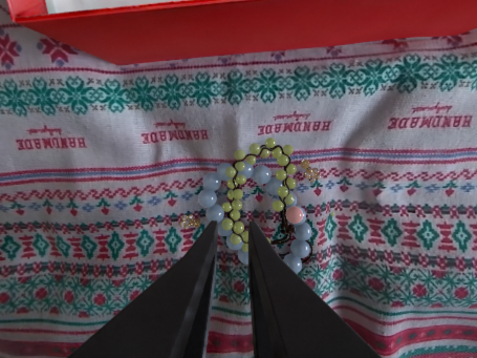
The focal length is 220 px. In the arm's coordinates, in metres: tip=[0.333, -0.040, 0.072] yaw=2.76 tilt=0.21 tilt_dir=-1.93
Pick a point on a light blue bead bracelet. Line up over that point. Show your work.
Light blue bead bracelet: pixel (209, 203)
Going straight down, the gripper lands at: (234, 205)
Gap right in the image ≈ -0.015 m
Gap up in the image ≈ 0.003 m
Image right, in the arm's axes = (cos(yaw), sin(yaw)) = (cos(2.76), sin(2.76)) = (-0.928, 0.372)
Image up, in the arm's axes = (-sin(yaw), cos(yaw)) = (-0.372, -0.928)
Move = gap right × image right + gap up × image up = -0.015 × (-0.928, 0.372) + 0.003 × (-0.372, -0.928) = (0.013, -0.008) m
New position = tip + move = (0.333, -0.040) + (0.013, -0.008) = (0.346, -0.048) m
Length of the move = √(0.013² + (-0.008)²) = 0.015 m
Already lined up (within 0.02 m)? 0.015 < 0.02, so yes
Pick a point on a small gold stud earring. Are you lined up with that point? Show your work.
Small gold stud earring: pixel (305, 165)
Going straight down, the gripper lands at: (234, 205)
Gap right in the image ≈ 0.042 m
Gap up in the image ≈ 0.027 m
Image right, in the arm's axes = (cos(yaw), sin(yaw)) = (cos(2.76), sin(2.76)) = (-0.928, 0.372)
Image up, in the arm's axes = (-sin(yaw), cos(yaw)) = (-0.372, -0.928)
Move = gap right × image right + gap up × image up = 0.042 × (-0.928, 0.372) + 0.027 × (-0.372, -0.928) = (-0.049, -0.009) m
New position = tip + move = (0.333, -0.040) + (-0.049, -0.009) = (0.284, -0.049) m
Length of the move = √((-0.049)² + (-0.009)²) = 0.050 m
Lined up (within 0.02 m)? 0.050 ≥ 0.02, so no
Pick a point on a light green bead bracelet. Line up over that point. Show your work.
Light green bead bracelet: pixel (263, 151)
Going straight down, the gripper lands at: (234, 205)
Gap right in the image ≈ 0.017 m
Gap up in the image ≈ 0.034 m
Image right, in the arm's axes = (cos(yaw), sin(yaw)) = (cos(2.76), sin(2.76)) = (-0.928, 0.372)
Image up, in the arm's axes = (-sin(yaw), cos(yaw)) = (-0.372, -0.928)
Move = gap right × image right + gap up × image up = 0.017 × (-0.928, 0.372) + 0.034 × (-0.372, -0.928) = (-0.028, -0.025) m
New position = tip + move = (0.333, -0.040) + (-0.028, -0.025) = (0.305, -0.065) m
Length of the move = √((-0.028)² + (-0.025)²) = 0.038 m
Already lined up (within 0.02 m)? 0.038 ≥ 0.02, so no
